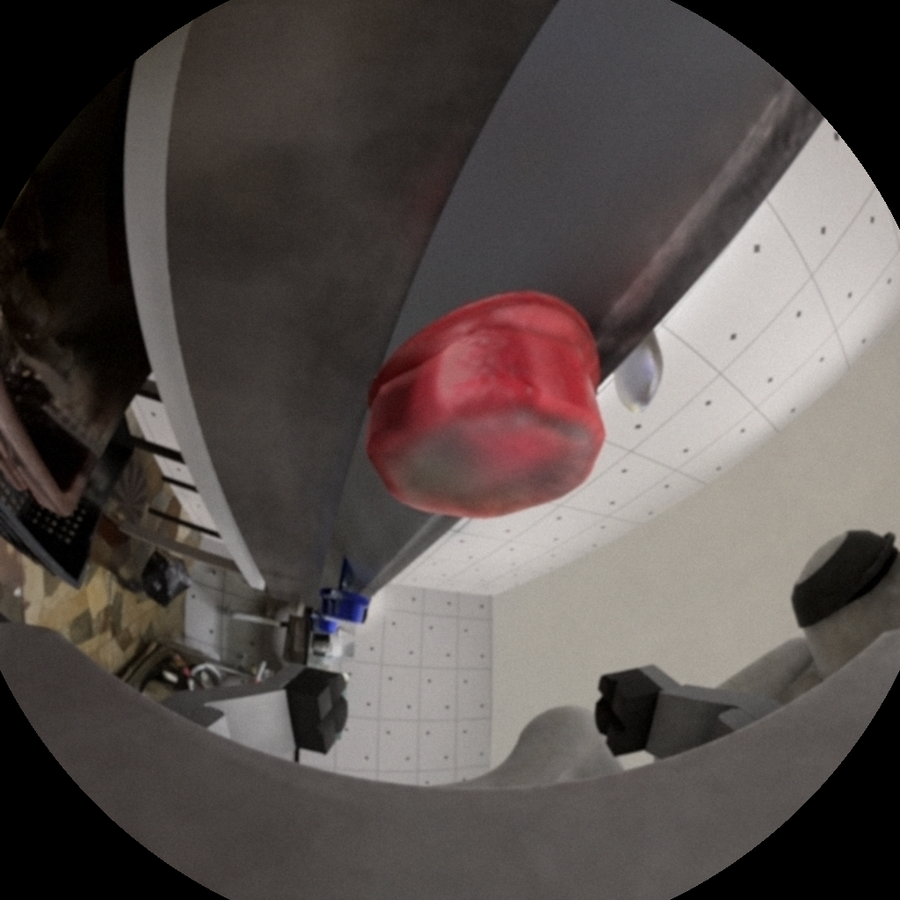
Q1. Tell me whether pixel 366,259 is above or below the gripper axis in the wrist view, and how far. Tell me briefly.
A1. Roughly 13.4 cm up.

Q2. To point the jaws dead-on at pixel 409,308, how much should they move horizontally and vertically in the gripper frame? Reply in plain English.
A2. 2.0 cm to the left and 11.8 cm up, then it's aligned.

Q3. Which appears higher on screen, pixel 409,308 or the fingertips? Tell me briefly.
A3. In the picture, pixel 409,308 appears higher than the fingertips.

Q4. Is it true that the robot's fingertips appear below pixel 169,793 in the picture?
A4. No.

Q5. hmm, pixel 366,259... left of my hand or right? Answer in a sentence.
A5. For pixel 366,259, it's left.

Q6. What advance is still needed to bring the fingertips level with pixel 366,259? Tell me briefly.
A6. Roughly 0.6 cm ahead of the tips.

